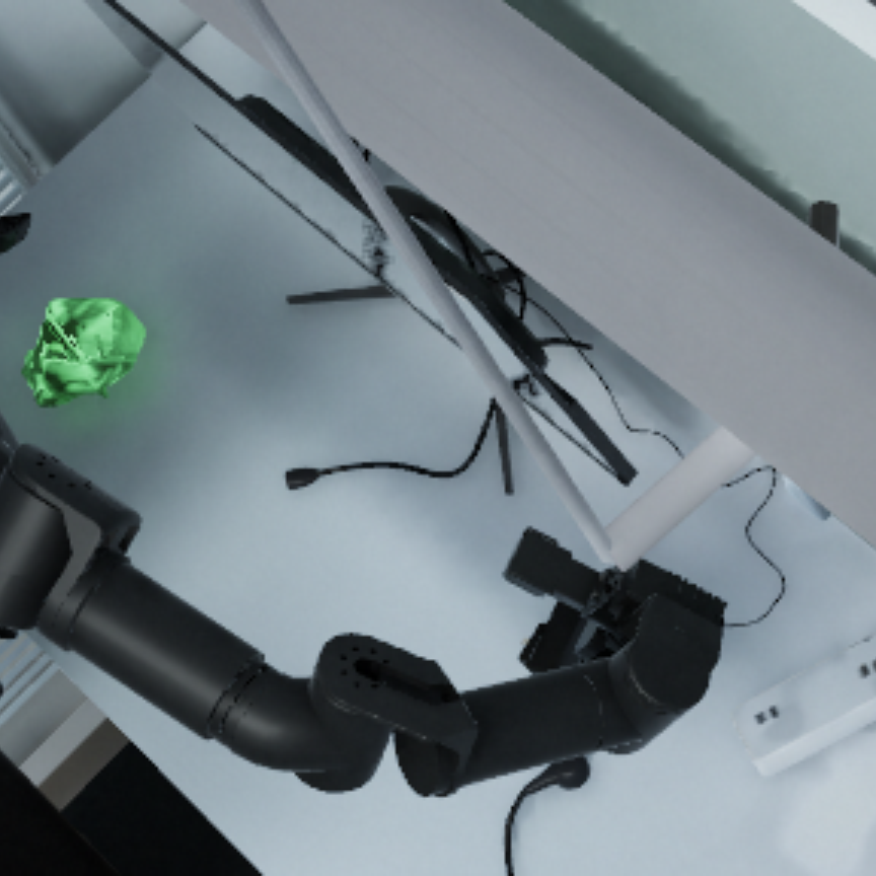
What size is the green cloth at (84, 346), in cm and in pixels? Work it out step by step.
Actual size ≈ 11.0 cm
Endpoints: (60, 403), (106, 298)
Size in the image = √((106 - 60)² + (403 - 298)²) = 115 px
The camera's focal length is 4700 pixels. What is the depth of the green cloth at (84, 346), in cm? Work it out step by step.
Depth = focal length · actual size / size in the image = 4700 · 11.0 / 115 = 449.6 cm
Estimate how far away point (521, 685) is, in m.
3.834
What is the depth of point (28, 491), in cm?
378.7
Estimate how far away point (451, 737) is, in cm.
373.6
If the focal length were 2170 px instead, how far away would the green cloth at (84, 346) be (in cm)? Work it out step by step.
Depth = focal length · actual size / size in the image = 2170 · 11.0 / 115 = 207.6 cm
